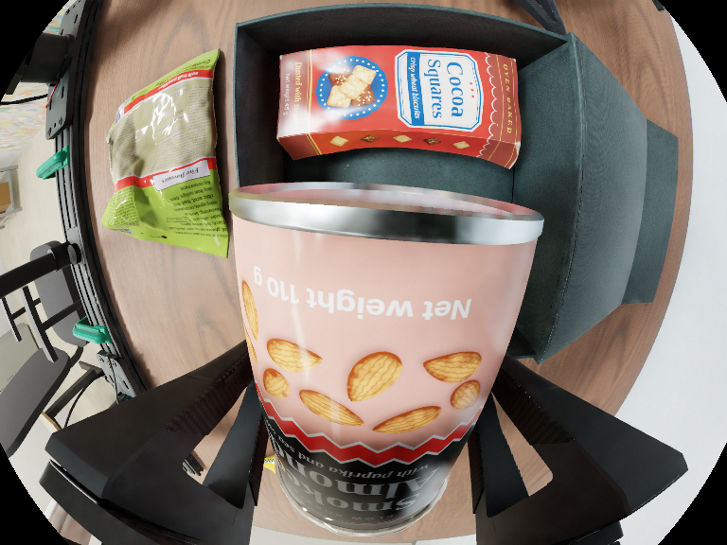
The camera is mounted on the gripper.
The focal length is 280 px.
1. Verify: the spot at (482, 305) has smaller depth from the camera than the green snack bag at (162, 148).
yes
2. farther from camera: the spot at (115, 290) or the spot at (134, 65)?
the spot at (115, 290)
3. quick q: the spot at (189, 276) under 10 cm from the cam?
no
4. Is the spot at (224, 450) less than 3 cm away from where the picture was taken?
no
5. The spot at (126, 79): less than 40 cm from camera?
yes
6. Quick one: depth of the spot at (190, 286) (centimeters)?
23.4 cm
